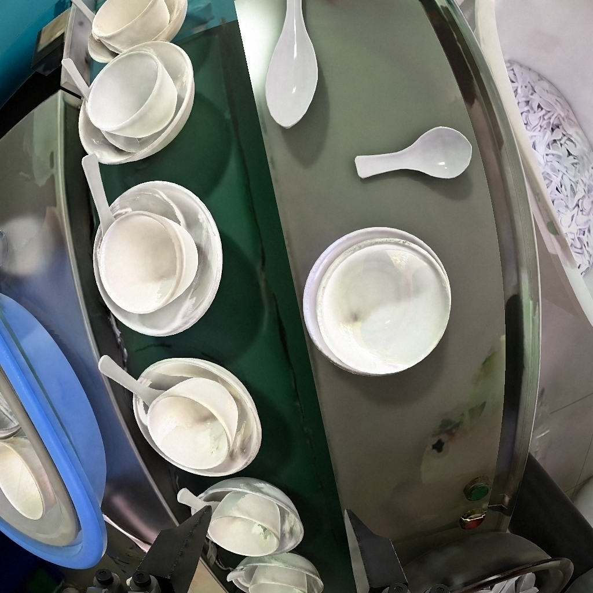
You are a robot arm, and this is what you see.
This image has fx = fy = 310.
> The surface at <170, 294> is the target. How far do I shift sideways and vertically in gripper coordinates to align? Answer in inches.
Left 2.9 inches, up 4.3 inches
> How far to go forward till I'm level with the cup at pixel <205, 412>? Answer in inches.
5.2 inches
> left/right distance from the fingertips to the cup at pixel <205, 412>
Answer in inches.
Left 2.9 inches
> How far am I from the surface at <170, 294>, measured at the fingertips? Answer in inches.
5.7 inches
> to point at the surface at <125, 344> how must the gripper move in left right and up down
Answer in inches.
Left 6.4 inches, up 2.5 inches
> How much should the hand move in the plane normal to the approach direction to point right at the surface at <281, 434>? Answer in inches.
Left 0.2 inches, down 0.8 inches
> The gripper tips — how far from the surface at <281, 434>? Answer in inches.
5.8 inches
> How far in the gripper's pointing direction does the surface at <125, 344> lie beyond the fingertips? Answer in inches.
5.6 inches
